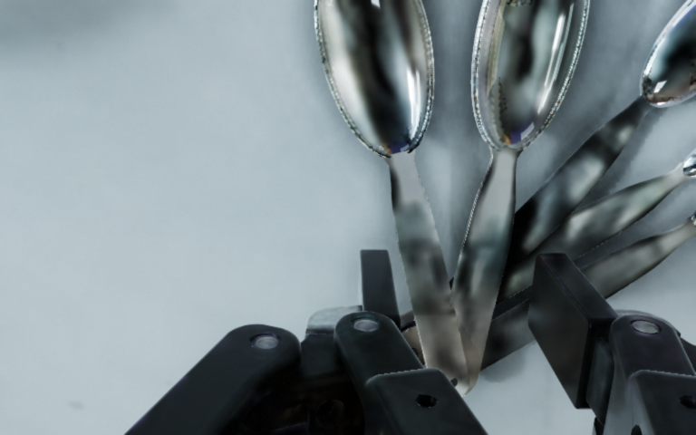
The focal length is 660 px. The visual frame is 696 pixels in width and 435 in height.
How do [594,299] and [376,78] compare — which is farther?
[376,78]

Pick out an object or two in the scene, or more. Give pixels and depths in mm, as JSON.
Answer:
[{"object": "silver measuring spoons", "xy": [513, 99], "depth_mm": 165}]

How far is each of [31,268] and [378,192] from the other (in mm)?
98

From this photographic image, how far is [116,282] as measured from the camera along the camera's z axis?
0.184m

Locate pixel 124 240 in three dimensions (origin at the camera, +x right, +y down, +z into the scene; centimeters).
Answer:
(-6.1, 0.6, 17.9)

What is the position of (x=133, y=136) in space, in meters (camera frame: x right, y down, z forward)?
(-0.055, -0.021, 0.170)

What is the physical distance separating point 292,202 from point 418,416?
95 mm

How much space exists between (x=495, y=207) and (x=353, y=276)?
0.145 feet

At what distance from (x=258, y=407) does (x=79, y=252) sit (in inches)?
3.57

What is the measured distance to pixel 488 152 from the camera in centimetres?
17.4

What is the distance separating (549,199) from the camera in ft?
0.565

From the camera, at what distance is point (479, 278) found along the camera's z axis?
0.574 feet

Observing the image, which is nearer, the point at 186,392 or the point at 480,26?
the point at 186,392

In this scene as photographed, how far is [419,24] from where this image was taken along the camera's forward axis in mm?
154

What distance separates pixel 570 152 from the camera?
0.571 ft

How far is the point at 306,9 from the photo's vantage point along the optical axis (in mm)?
160

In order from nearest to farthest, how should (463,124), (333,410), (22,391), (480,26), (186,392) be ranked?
1. (186,392)
2. (333,410)
3. (480,26)
4. (463,124)
5. (22,391)

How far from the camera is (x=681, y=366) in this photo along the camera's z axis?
0.366 feet
